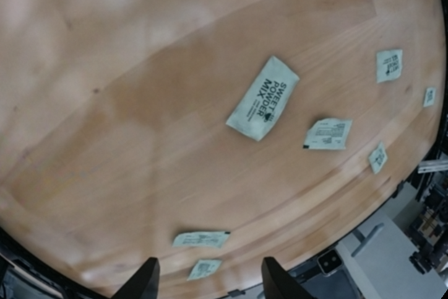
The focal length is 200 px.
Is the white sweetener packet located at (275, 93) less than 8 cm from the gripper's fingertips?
Nope.
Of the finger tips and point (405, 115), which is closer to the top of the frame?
Point (405, 115).
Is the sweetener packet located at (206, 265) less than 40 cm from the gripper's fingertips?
Yep.
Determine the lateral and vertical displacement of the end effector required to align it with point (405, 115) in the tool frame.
Right by 29.0 cm, up by 5.6 cm.
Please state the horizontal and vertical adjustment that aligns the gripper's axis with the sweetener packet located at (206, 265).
Left by 0.5 cm, down by 14.8 cm.
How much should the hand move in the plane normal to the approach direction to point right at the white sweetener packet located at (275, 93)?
Right by 4.7 cm, up by 7.6 cm.
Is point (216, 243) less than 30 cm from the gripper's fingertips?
Yep.
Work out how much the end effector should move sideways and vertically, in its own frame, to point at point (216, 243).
Right by 0.7 cm, down by 9.5 cm.
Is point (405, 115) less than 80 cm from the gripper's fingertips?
Yep.
